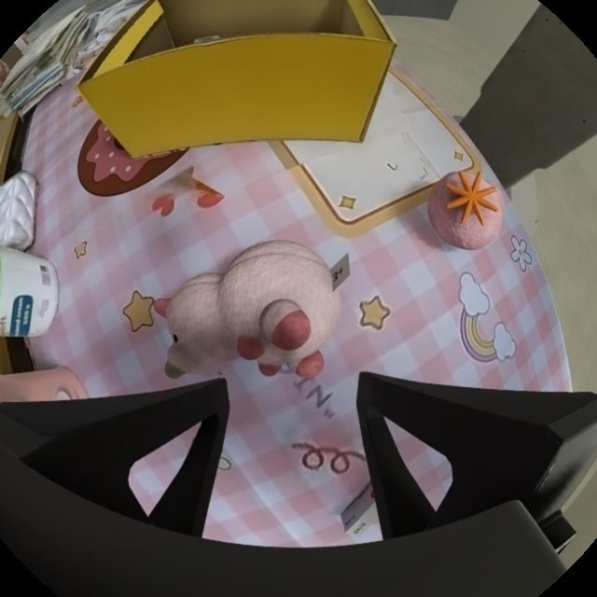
Question: What's the distance from my viewpoint to the white jar near column 40, row 296?
1: 6.6 inches
2: 4.1 inches
Answer: 1

Question: what's the real distance the small pink plush toy near column 469, row 208 to the pink plush pig near column 285, row 309
1: 5.5 inches
2: 11.2 inches
3: 7.9 inches
Answer: 1

Question: How far away from the viewer does the small pink plush toy near column 469, row 208 sit?
1: 1.2 inches
2: 2.0 inches
3: 3.4 inches
4: 5.7 inches
Answer: 4

Question: For this image, is the camera closer to the spot at column 231, row 56 or not, when compared with the spot at column 32, row 267?
1: No
2: Yes
Answer: 2

Question: So is the pink plush pig near column 285, row 309 further from the camera than 6 inches, would you say?
1: Yes
2: No
Answer: 2

Question: If I'm looking through this camera, how far away is the spot at column 266, row 336?
1: 9.4 inches
2: 4.9 inches
3: 18.0 inches
Answer: 2

Question: what depth is the spot at column 433, row 196 at
1: 7.1 inches
2: 4.5 inches
Answer: 1

Question: Depth estimate for the spot at column 218, row 312, please.
1: 10.9 inches
2: 5.6 inches
Answer: 2

